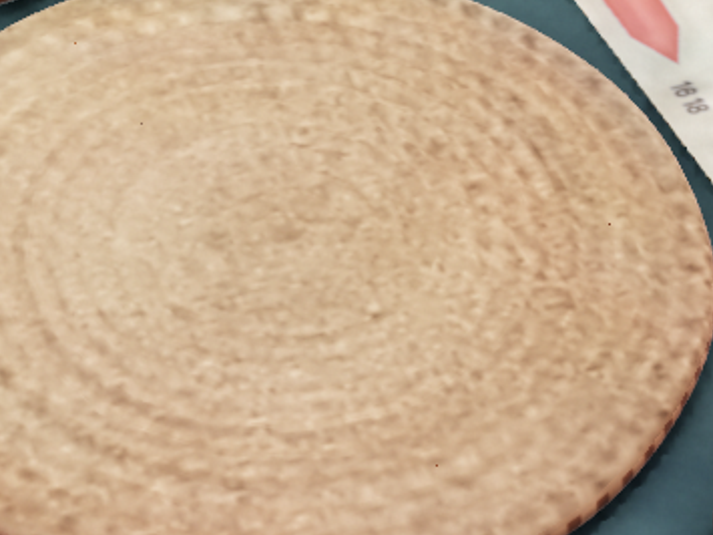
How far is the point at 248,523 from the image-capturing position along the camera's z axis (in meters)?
0.314

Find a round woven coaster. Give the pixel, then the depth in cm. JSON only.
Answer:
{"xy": [460, 306], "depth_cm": 34.9}

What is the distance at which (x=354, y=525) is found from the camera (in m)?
0.315

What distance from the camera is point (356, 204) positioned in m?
0.364

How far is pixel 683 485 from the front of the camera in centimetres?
33.2

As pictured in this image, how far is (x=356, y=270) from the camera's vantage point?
353mm

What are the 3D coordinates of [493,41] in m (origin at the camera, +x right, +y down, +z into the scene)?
(0.027, -0.045, 0.398)

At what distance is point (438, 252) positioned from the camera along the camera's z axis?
1.171ft

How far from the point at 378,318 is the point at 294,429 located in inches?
1.13

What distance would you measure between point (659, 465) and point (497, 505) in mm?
33

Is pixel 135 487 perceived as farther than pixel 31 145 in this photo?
No

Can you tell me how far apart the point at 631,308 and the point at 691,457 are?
0.097 feet

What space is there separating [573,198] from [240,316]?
0.068 m

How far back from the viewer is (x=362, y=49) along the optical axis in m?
0.395

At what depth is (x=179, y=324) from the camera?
34.2 cm

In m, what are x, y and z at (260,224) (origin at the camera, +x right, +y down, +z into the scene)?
(-0.017, -0.008, 0.360)
